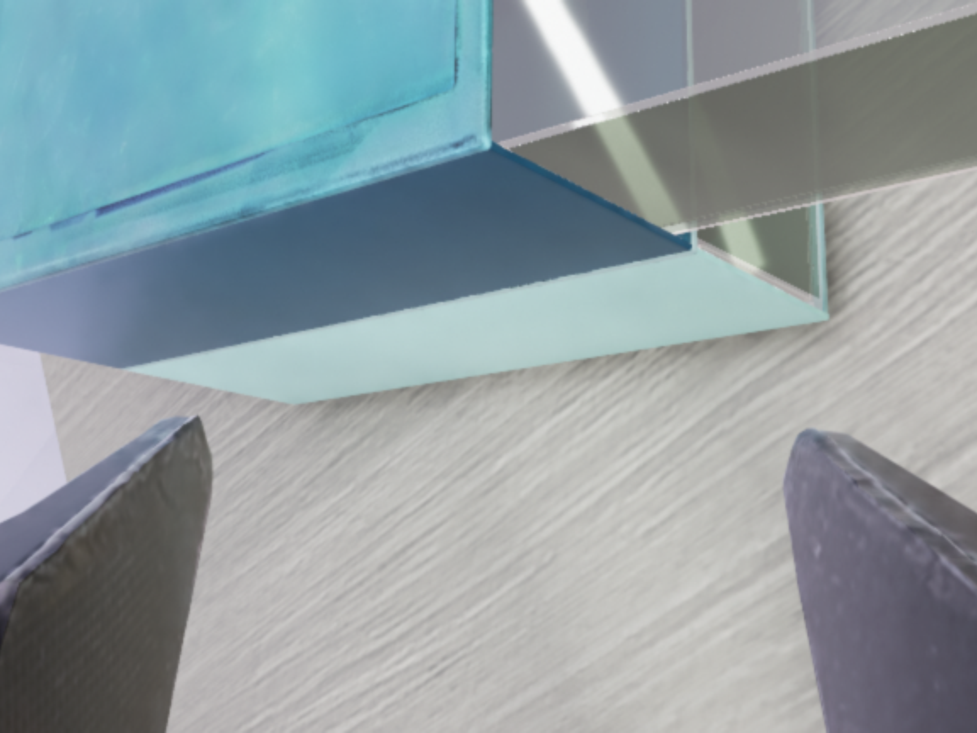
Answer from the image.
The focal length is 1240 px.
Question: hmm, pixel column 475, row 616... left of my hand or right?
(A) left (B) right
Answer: (A) left

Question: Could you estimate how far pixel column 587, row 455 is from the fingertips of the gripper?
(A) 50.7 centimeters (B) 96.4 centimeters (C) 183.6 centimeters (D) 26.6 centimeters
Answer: (D) 26.6 centimeters

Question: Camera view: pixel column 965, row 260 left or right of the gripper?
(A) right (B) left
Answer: (A) right

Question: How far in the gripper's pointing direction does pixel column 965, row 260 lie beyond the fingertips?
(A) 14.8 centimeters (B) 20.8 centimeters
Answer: (A) 14.8 centimeters

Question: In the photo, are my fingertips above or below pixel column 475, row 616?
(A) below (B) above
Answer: (B) above

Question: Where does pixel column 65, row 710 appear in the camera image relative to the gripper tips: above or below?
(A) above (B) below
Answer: (B) below

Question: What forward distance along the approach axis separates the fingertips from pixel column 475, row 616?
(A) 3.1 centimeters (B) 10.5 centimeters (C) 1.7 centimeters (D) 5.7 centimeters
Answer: (B) 10.5 centimeters

